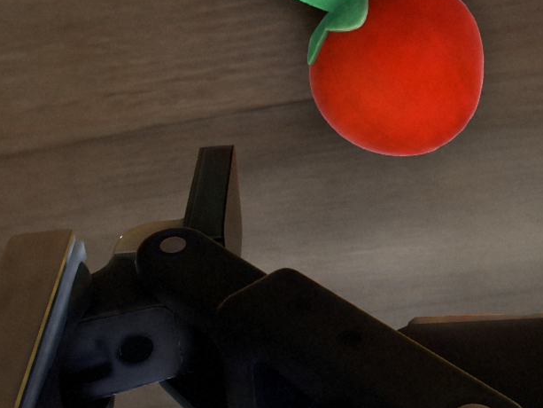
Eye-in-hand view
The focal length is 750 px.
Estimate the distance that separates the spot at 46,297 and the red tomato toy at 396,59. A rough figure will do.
approx 13 cm

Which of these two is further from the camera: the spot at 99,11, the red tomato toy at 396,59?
The spot at 99,11 is farther.

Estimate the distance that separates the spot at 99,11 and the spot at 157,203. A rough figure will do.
I'd say 8 cm.

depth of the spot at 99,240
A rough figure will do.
About 29 cm.

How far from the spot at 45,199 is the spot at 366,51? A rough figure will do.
About 14 cm, straight-line.

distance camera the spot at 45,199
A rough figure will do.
28 cm from the camera.

